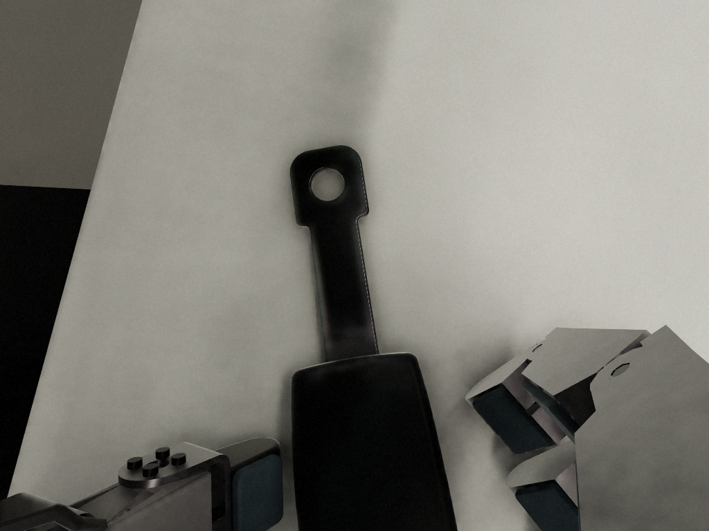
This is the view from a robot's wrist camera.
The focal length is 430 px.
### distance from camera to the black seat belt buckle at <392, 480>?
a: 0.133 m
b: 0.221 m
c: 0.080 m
a

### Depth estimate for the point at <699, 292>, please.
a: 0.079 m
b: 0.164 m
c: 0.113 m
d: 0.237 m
b

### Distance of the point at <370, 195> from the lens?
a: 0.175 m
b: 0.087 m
a

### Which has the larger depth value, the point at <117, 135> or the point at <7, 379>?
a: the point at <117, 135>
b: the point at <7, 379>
b

